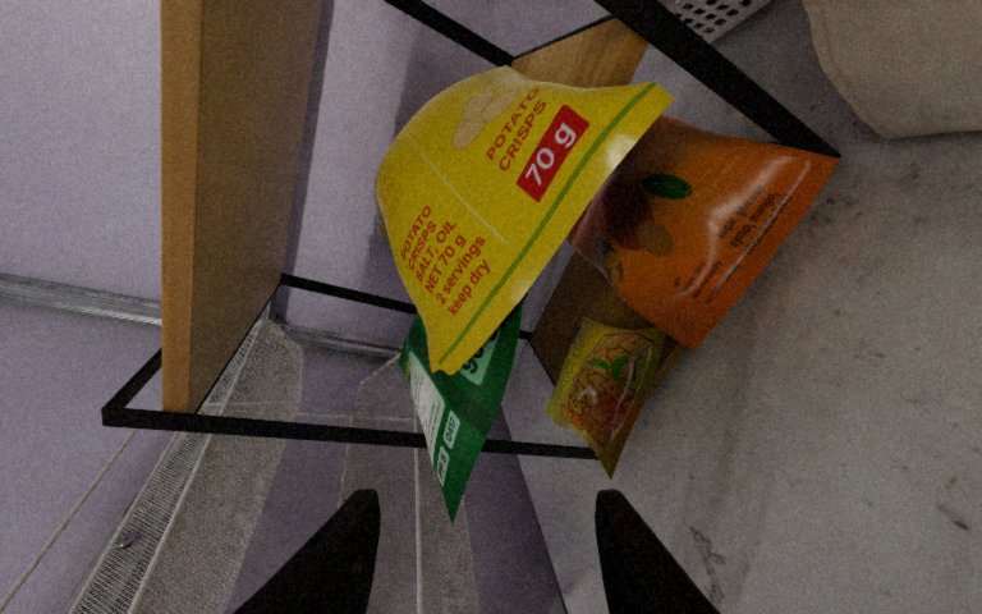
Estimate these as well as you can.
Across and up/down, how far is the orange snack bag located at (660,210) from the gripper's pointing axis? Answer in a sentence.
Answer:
To center the orange snack bag located at (660,210) on the tool axis, the gripper moves 11.5 cm right and 5.4 cm up.
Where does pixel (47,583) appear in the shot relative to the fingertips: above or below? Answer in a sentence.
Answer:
In the shot, pixel (47,583) is below the fingertips.
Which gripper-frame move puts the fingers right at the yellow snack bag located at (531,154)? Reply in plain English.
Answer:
1.6 cm right, 8.8 cm up and 10.8 cm forward to reach the yellow snack bag located at (531,154).
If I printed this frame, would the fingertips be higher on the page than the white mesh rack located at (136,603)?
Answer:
Yes.
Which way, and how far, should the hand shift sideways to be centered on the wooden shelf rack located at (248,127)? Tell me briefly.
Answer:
About 13.5 cm left, I think.
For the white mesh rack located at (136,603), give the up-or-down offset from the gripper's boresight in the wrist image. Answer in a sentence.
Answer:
Move 11.8 cm down.
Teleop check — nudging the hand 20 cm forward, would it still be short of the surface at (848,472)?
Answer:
No
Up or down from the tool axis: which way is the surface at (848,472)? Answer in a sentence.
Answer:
In the tool frame, pointing straight at the surface at (848,472) requires the gripper to move down.
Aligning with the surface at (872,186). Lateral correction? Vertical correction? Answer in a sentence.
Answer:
Jog 22.2 cm right and 7.2 cm up.
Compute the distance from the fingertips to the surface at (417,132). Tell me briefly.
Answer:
Looks like 20.9 cm.
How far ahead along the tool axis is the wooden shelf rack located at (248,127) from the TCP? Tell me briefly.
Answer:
14.2 cm in the pointing direction.
